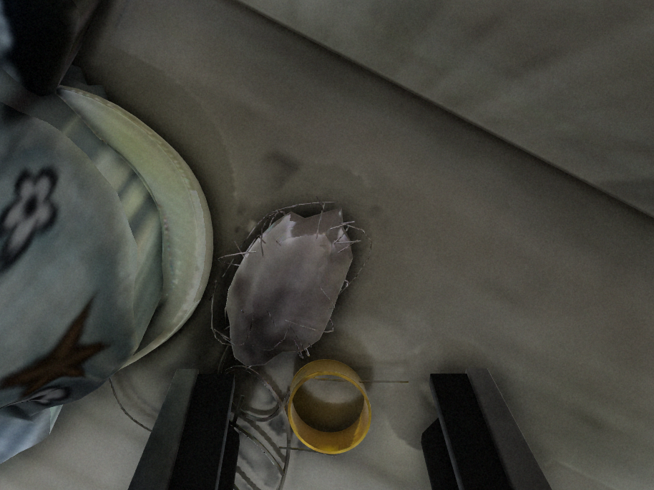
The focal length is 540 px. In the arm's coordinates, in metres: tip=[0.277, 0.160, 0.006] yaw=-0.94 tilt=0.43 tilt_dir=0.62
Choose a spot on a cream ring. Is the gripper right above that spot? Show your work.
Cream ring: at (142, 143)
Going straight down, the gripper lands at: (329, 389)
Offset right in the image ≈ -0.039 m
Offset up in the image ≈ 0.057 m
Image right, in the arm's axes = (cos(yaw), sin(yaw)) = (cos(-0.94), sin(-0.94)) = (0.590, -0.808)
Image up, in the arm's axes = (-sin(yaw), cos(yaw)) = (0.808, 0.590)
Move = offset right · image right + offset up · image up = -0.039 · (0.590, -0.808) + 0.057 · (0.808, 0.590) = (0.023, 0.065) m
Target = tip + move = (0.277, 0.160) + (0.023, 0.065) = (0.300, 0.225) m
Distance to move = √(0.023² + 0.065²) = 0.069 m
Lined up (within 0.02 m)? 0.069 ≥ 0.02, so no
